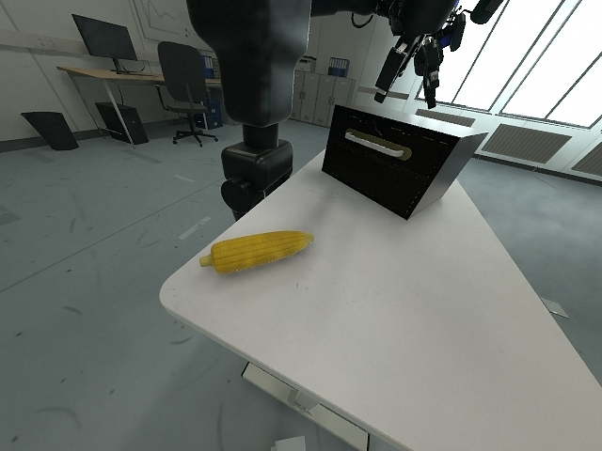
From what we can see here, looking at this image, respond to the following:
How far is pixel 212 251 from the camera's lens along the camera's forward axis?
261 mm

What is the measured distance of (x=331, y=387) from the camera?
199 millimetres

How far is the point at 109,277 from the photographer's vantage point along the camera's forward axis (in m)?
1.018

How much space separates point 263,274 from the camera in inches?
11.70

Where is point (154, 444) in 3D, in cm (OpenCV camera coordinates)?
(-49.2, 74.0, 60.4)

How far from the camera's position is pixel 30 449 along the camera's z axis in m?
0.568

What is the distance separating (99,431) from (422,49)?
1633mm

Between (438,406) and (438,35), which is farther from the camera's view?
(438,35)

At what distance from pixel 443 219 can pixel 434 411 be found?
0.460 m

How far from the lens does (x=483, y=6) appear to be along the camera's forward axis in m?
0.224

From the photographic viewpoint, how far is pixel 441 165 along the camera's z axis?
0.383m

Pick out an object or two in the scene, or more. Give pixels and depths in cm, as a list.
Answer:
- drawer box (423, 163): 40.9 cm
- yellow corn (277, 243): 29.2 cm

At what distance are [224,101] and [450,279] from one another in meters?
0.699

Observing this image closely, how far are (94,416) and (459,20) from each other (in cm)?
170.9

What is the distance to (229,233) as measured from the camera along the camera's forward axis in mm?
360

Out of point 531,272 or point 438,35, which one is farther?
point 531,272

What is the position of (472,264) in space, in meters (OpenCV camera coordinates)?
(0.363, 0.083, 0.380)

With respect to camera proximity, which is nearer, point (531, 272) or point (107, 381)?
point (107, 381)
